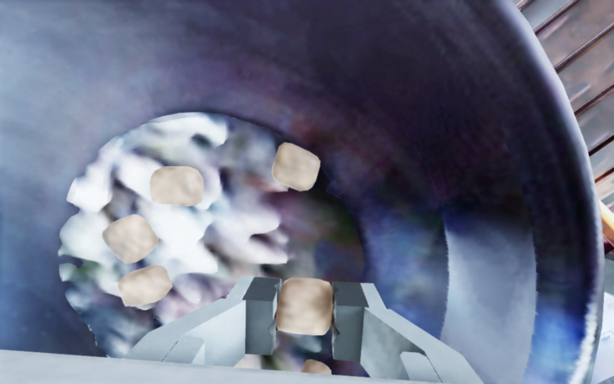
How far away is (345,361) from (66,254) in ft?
0.52

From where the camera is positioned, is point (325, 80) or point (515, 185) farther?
point (325, 80)

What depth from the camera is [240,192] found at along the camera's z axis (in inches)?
4.55

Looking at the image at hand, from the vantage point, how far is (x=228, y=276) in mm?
119

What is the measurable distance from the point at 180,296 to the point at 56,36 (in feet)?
0.40

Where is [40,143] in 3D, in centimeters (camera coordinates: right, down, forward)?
(-11.8, -2.1, 10.2)

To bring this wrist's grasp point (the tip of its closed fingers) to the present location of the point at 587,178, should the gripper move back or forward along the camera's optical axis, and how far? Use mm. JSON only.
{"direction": "back", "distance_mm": 27}

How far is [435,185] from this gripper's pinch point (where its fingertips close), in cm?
6.6

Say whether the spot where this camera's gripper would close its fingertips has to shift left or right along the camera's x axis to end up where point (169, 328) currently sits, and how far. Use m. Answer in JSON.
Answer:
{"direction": "left", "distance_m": 0.032}

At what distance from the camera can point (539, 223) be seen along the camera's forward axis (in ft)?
0.22

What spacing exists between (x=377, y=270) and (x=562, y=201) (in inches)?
2.84

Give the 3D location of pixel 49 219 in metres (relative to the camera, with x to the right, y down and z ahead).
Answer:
(-0.129, 0.014, 0.115)

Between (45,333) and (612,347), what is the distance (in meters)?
1.29

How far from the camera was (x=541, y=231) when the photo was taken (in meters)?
0.07

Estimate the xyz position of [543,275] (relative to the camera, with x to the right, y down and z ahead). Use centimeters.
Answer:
(7.3, 2.6, 7.1)

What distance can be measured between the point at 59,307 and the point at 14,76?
11.2 centimetres

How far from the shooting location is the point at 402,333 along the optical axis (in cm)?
5.5

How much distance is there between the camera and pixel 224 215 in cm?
11.4

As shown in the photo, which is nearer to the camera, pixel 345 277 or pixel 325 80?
pixel 325 80

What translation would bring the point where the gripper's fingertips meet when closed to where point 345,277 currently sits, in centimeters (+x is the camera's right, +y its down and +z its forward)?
(2.0, 0.4, 2.8)

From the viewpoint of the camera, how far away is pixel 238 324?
6.6 cm

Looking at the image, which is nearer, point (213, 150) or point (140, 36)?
point (140, 36)

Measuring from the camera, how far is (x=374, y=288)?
0.254 ft

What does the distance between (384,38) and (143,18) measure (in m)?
0.09

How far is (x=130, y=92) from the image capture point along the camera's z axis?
3.97 inches
